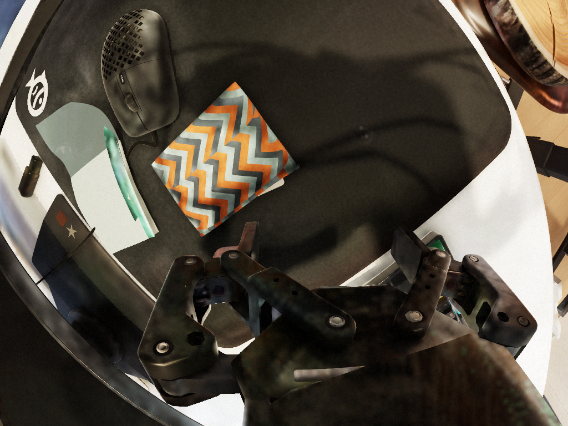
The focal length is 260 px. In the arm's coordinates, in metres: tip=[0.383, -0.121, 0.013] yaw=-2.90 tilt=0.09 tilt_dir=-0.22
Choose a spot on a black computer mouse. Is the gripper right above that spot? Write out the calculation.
Black computer mouse: pixel (129, 70)
Where the gripper would land: (321, 208)
Offset right in the image ≈ -0.146 m
Offset up in the image ≈ 0.114 m
Image right, in the arm's axes = (cos(yaw), sin(yaw)) = (cos(-2.90), sin(-2.90)) = (-0.971, -0.239)
Image up, in the arm's axes = (-sin(yaw), cos(yaw)) = (0.239, -0.971)
Move = offset right × image right + offset up × image up = -0.146 × (-0.971, -0.239) + 0.114 × (0.239, -0.971) = (0.169, -0.076) m
New position = tip + move = (0.383, -0.121) + (0.169, -0.076) = (0.552, -0.197) m
Distance to move = √(0.169² + (-0.076)²) = 0.185 m
Lined up (within 0.02 m)? 0.185 ≥ 0.02, so no
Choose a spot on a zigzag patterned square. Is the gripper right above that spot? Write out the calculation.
Zigzag patterned square: pixel (237, 147)
Where the gripper would land: (321, 208)
Offset right in the image ≈ -0.065 m
Offset up in the image ≈ 0.049 m
Image right, in the arm's axes = (cos(yaw), sin(yaw)) = (cos(-2.90), sin(-2.90)) = (-0.971, -0.239)
Image up, in the arm's axes = (-sin(yaw), cos(yaw)) = (0.239, -0.971)
Move = offset right × image right + offset up × image up = -0.065 × (-0.971, -0.239) + 0.049 × (0.239, -0.971) = (0.075, -0.032) m
New position = tip + move = (0.383, -0.121) + (0.075, -0.032) = (0.458, -0.153) m
Distance to move = √(0.075² + (-0.032)²) = 0.082 m
Lined up (within 0.02 m)? 0.082 ≥ 0.02, so no
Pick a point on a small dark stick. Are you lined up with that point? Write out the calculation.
Small dark stick: pixel (24, 184)
Where the gripper would land: (321, 208)
Offset right in the image ≈ -0.358 m
Offset up in the image ≈ 0.022 m
Image right, in the arm's axes = (cos(yaw), sin(yaw)) = (cos(-2.90), sin(-2.90)) = (-0.971, -0.239)
Image up, in the arm's axes = (-sin(yaw), cos(yaw)) = (0.239, -0.971)
Move = offset right × image right + offset up × image up = -0.358 × (-0.971, -0.239) + 0.022 × (0.239, -0.971) = (0.353, 0.064) m
New position = tip + move = (0.383, -0.121) + (0.353, 0.064) = (0.736, -0.057) m
Distance to move = √(0.353² + 0.064²) = 0.359 m
Lined up (within 0.02 m)? 0.359 ≥ 0.02, so no
